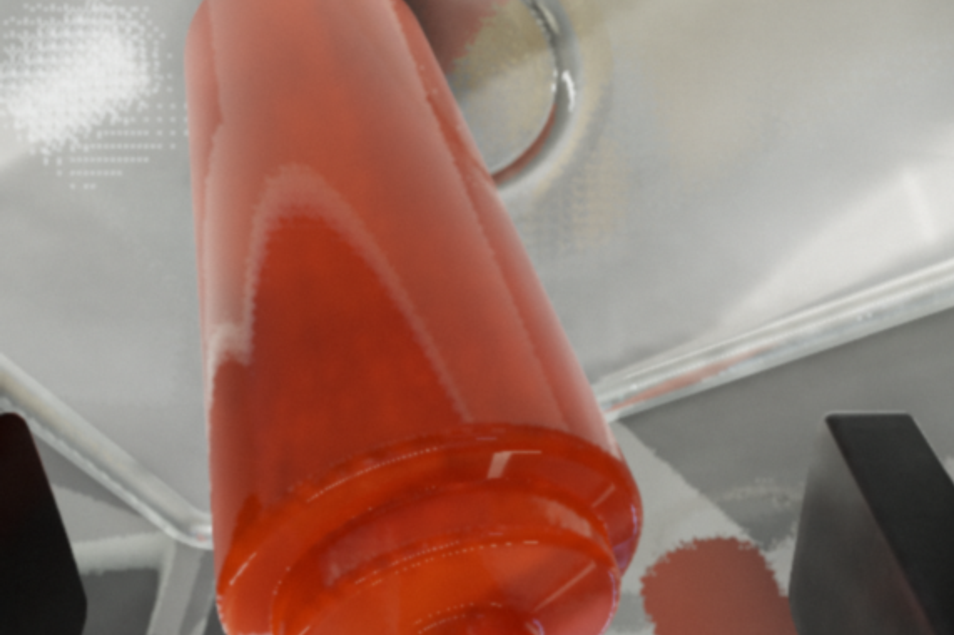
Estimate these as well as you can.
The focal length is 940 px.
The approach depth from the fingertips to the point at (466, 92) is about 2.9 in.
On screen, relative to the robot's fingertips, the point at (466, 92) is higher.
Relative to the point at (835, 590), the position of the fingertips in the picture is higher.
